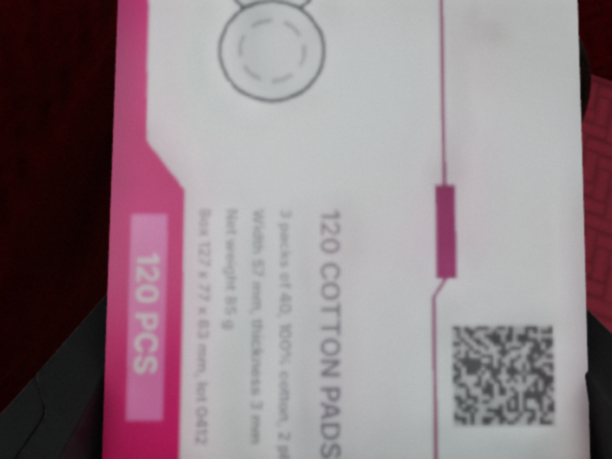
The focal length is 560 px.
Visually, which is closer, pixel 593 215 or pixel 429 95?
pixel 429 95

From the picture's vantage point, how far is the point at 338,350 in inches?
3.48

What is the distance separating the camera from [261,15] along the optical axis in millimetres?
92

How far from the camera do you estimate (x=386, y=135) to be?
9.1cm

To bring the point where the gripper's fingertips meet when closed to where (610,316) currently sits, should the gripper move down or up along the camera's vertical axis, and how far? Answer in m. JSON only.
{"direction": "down", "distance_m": 0.032}

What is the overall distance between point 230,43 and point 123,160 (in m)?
0.03

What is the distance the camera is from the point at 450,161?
9.1 centimetres

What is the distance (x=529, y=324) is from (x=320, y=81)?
51 millimetres

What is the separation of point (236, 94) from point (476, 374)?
0.06 meters

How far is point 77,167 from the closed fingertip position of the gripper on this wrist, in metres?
0.10

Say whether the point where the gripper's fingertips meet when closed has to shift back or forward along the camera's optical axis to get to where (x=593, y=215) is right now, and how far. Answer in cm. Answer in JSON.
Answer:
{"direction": "forward", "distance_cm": 14.8}

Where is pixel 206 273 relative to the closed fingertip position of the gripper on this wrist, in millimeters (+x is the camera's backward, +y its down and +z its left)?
(30, -1, 20)

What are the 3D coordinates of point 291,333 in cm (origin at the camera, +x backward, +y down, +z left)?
(-8.8, 1.6, 0.2)

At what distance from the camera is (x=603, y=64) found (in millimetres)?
282

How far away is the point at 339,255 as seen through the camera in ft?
0.29

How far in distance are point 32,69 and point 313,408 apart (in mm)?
117

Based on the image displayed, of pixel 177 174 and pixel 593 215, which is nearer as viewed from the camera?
pixel 177 174

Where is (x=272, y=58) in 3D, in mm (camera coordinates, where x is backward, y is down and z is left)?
(-92, -28, 6)

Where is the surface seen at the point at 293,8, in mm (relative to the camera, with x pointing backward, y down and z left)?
(-93, -37, 2)

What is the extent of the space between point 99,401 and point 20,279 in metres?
0.10

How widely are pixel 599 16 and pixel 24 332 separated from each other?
0.28 metres

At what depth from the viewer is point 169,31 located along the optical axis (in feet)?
0.30

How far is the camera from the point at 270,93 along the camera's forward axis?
91 mm

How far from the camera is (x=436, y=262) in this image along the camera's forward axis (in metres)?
0.09

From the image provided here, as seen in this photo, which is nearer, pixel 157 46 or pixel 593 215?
pixel 157 46
